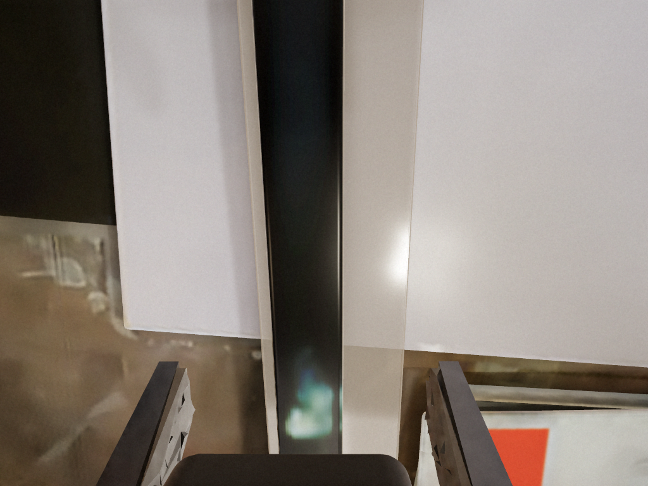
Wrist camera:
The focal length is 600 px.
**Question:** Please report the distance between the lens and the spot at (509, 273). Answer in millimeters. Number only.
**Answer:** 230

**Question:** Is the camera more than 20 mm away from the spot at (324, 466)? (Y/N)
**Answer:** Y

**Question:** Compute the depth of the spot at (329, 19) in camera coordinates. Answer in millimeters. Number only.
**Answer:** 175

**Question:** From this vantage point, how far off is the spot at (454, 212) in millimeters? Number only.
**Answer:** 218

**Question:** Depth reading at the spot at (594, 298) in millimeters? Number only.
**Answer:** 235

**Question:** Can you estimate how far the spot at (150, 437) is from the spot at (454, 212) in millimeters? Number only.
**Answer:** 139

